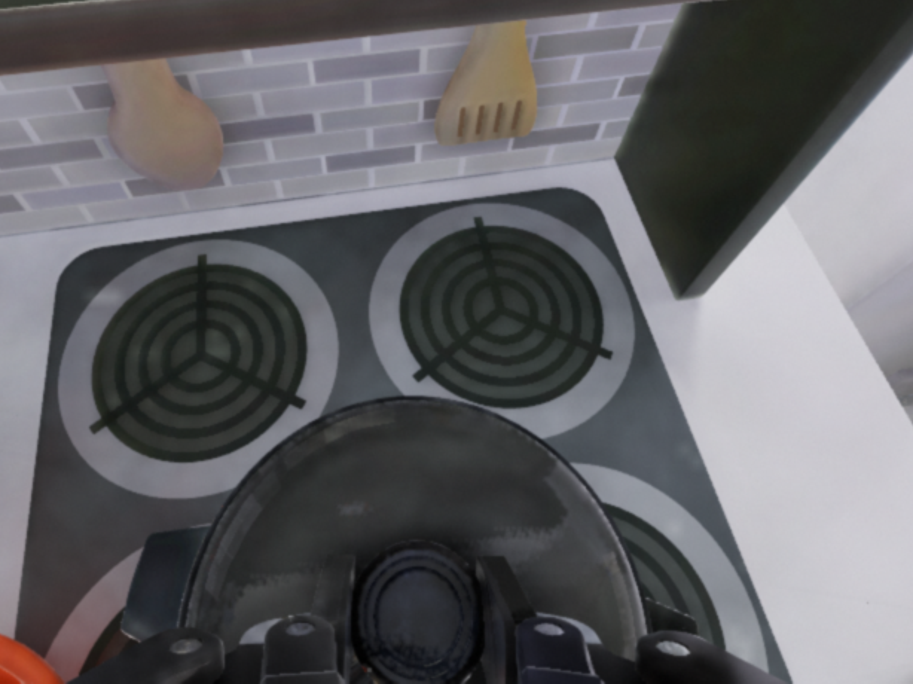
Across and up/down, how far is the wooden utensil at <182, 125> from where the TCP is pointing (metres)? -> 0.089 to the left; 0.142 up
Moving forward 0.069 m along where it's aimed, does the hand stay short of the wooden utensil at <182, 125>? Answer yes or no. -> Yes.
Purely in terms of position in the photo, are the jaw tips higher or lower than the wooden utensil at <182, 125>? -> Lower.
